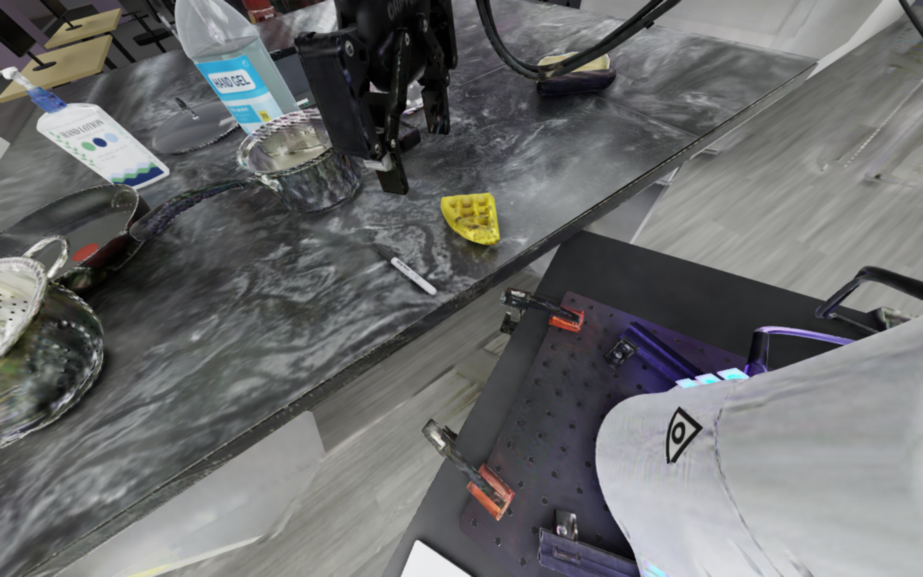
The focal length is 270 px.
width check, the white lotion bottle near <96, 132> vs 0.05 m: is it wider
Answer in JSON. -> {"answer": true}
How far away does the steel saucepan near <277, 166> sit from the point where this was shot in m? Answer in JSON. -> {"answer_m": 0.497}
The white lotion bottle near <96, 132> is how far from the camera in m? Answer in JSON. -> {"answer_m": 0.511}
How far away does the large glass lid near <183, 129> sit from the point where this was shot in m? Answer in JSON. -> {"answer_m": 0.659}
